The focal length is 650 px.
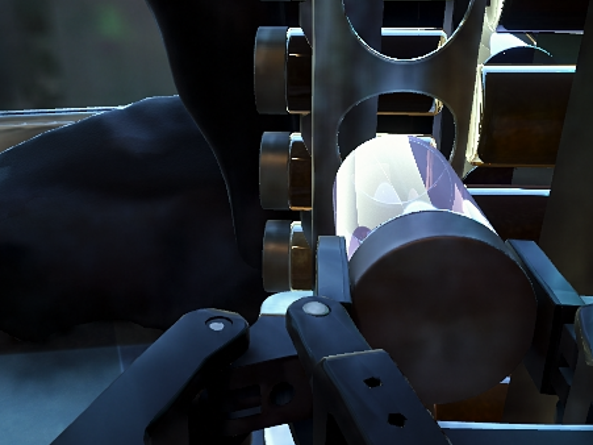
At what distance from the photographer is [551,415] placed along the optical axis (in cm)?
32.0

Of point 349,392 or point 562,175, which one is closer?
point 349,392

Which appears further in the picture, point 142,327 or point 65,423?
point 142,327

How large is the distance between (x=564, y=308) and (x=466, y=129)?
0.136 meters

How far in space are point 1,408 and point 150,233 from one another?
160 millimetres

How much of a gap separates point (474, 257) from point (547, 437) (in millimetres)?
48

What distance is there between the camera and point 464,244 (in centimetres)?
13.6

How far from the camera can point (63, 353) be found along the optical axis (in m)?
0.493

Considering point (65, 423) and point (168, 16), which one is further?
point (65, 423)

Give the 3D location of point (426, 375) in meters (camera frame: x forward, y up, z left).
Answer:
(0.148, -0.035, -0.030)

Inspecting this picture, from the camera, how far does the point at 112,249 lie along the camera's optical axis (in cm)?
49.8

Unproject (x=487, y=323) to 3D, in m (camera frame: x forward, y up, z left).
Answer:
(0.143, -0.022, -0.042)

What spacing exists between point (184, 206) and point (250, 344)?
37.2cm

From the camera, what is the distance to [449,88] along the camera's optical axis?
0.233 metres

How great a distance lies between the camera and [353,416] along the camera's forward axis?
89 millimetres

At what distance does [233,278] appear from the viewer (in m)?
0.485

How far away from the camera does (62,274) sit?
49.3cm
